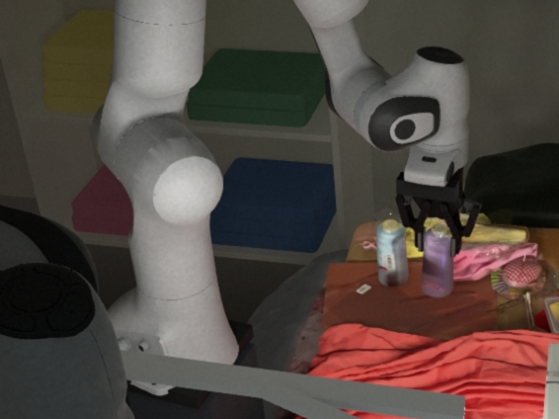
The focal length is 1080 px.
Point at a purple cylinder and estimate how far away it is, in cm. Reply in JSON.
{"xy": [435, 236], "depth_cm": 171.7}
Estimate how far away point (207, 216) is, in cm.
142.1
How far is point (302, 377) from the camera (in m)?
0.87
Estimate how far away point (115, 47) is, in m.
1.31
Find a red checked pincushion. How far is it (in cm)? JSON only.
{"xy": [532, 276], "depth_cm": 185.9}
